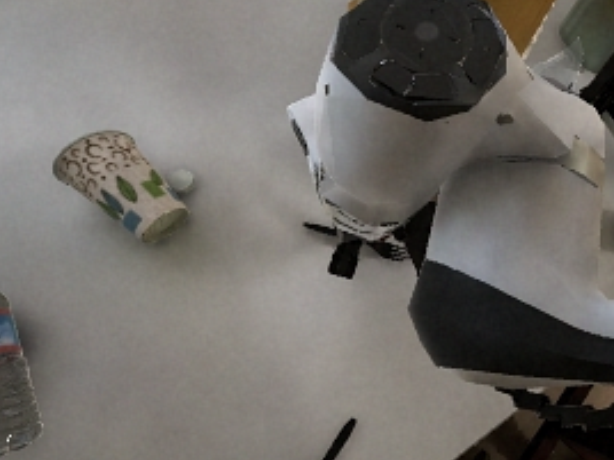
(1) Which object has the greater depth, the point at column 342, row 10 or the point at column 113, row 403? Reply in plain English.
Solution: The farther one is the point at column 342, row 10.
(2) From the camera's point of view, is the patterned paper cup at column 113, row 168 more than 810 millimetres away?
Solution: No
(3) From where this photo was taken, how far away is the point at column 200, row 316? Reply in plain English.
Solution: 492 millimetres.
